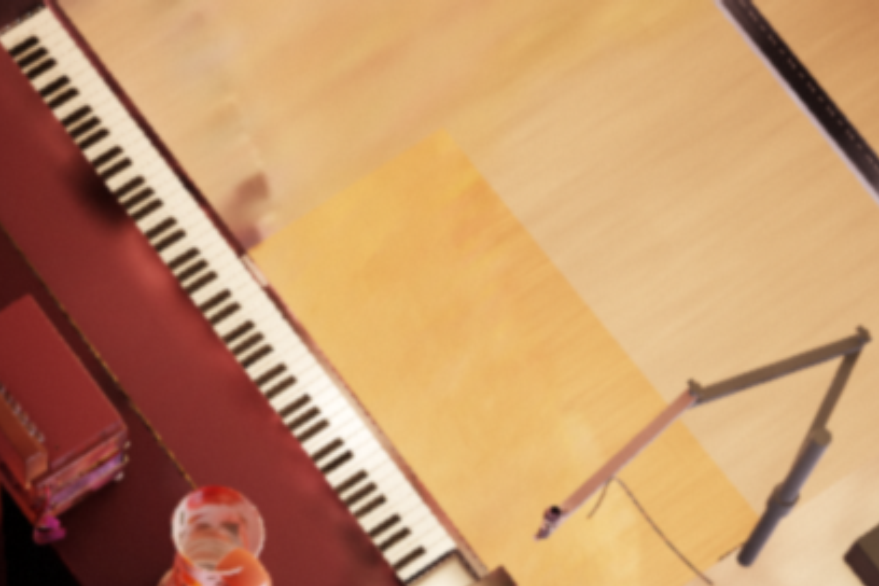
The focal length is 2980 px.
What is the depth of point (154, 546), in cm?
437.8
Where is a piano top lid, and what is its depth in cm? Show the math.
Pixel: (85, 253)
Endpoints: (86, 339), (174, 274)
Span in pixels = sqrt((174 - 86)^2 + (339 - 274)^2) = 109 px
Actual span: about 17.1 cm
Distance from the camera = focal length * actual span / span in pixels = 2980 * 17.1 / 109 = 467.5 cm
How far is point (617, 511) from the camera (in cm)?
581.2
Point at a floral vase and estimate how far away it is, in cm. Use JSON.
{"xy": [220, 554], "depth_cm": 426.7}
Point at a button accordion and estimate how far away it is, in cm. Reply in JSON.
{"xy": [72, 451], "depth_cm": 418.4}
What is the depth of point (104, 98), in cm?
523.9
